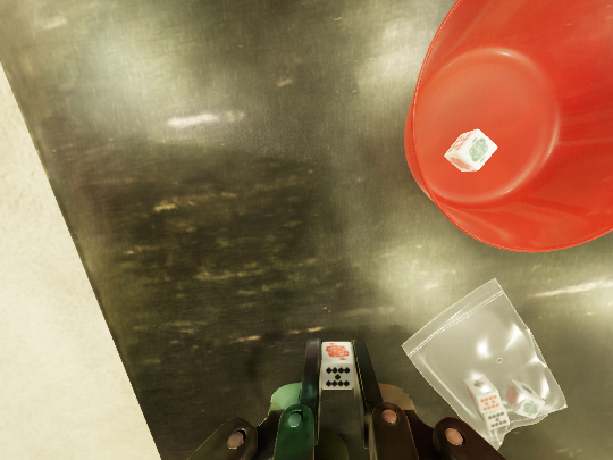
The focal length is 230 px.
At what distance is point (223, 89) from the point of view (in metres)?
0.141

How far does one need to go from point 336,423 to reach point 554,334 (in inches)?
7.03

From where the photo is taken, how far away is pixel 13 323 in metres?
0.668

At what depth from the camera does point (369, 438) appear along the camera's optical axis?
0.281 feet

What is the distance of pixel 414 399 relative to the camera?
0.174 m

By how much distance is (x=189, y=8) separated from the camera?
0.440 feet

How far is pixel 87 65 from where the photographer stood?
0.146 meters

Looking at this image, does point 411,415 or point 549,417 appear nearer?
point 411,415

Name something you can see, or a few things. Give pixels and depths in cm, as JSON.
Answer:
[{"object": "small clear bag", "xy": [505, 378], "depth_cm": 14.6}]

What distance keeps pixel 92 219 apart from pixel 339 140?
0.170 m

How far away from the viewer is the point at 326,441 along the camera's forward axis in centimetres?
17.6

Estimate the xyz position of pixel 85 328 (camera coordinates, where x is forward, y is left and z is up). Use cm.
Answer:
(65.6, 56.6, -25.7)

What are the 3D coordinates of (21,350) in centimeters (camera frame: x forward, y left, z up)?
(68.6, 74.9, -31.9)

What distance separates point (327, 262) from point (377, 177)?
0.065 meters

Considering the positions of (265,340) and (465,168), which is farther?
(265,340)

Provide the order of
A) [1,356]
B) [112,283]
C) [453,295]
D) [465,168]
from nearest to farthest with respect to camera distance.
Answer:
[465,168], [453,295], [112,283], [1,356]

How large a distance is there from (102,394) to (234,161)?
0.906 metres

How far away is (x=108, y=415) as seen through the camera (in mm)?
714
